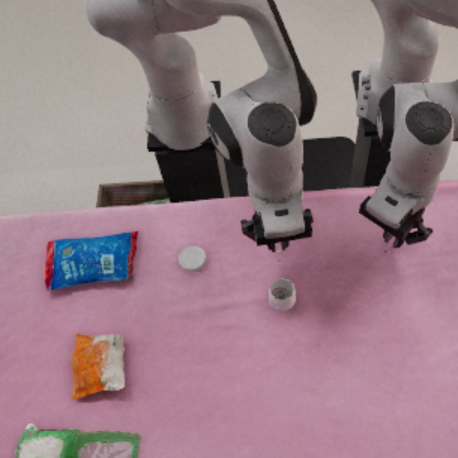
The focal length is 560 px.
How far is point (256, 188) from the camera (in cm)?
85.5
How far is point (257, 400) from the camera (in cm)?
96.4
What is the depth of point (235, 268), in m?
1.108
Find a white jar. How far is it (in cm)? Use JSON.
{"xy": [286, 286], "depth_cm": 105.9}
